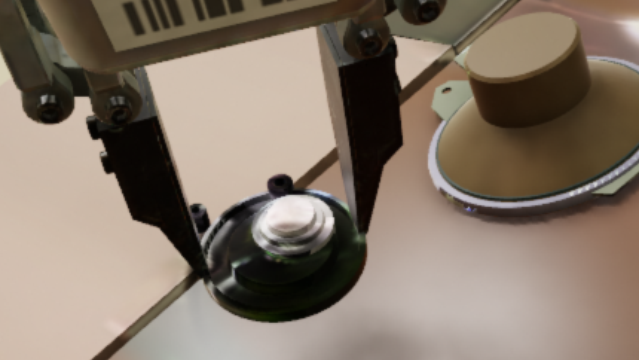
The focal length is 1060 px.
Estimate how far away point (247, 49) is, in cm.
42.8
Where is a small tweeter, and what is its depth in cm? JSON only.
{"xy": [299, 277], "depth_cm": 25.8}
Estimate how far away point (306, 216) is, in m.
0.26
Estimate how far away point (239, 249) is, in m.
0.27
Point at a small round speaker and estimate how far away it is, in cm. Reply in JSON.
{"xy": [516, 159], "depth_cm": 29.3}
